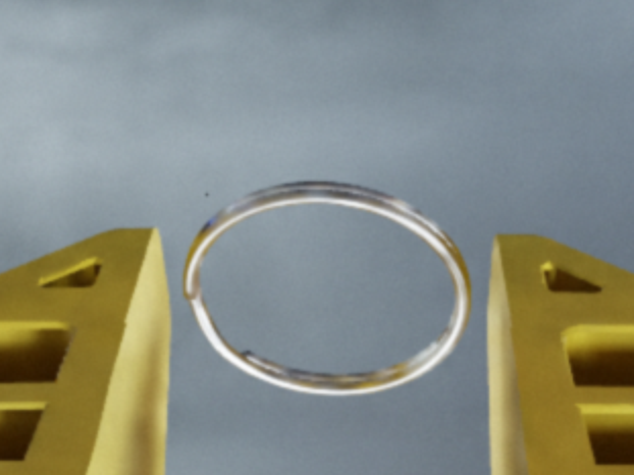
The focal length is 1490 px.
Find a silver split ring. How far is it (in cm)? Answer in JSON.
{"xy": [245, 363], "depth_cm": 15.1}
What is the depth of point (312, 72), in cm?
17.0
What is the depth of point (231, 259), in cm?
19.4
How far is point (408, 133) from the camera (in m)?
0.177
